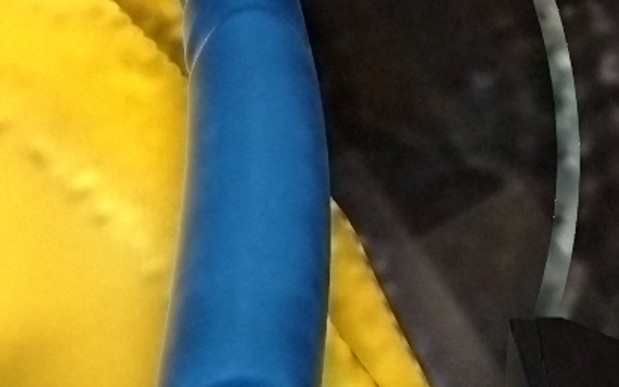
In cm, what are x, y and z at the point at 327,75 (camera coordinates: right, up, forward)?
(0.2, 1.1, 15.9)

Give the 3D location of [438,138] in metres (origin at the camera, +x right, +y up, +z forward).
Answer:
(0.011, 0.005, 0.158)

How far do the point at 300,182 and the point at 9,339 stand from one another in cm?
3.1

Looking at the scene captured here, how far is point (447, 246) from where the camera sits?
0.507 ft

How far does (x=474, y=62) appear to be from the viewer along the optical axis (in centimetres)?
16.0

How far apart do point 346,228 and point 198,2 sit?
0.027 metres

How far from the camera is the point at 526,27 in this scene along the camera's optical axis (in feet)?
0.531

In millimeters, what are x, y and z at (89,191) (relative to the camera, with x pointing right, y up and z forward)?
(-18, 0, 147)

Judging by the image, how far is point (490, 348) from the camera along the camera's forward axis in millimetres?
152

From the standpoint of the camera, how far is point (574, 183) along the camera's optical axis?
157mm

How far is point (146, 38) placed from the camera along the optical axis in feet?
0.496

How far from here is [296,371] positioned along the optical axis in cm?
12.4

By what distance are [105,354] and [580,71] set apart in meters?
0.051

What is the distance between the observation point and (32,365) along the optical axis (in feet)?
0.467

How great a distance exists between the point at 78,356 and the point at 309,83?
30 mm

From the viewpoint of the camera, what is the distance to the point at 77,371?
142 mm
